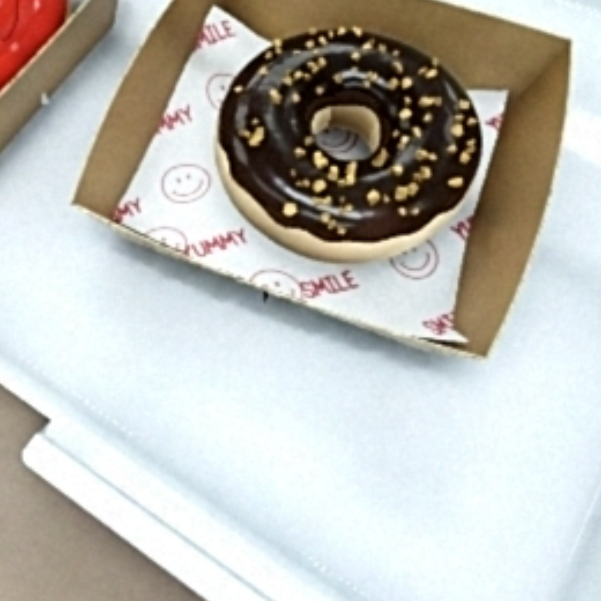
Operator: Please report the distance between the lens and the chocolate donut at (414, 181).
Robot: 197 millimetres
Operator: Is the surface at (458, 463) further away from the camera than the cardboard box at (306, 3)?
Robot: no
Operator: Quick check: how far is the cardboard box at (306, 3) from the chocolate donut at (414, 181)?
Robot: 100 millimetres
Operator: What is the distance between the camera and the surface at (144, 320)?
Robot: 206 millimetres
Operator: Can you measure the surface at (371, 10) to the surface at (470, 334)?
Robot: 135 millimetres
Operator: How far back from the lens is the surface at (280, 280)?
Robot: 195 millimetres
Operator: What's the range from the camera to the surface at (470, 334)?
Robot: 195 millimetres
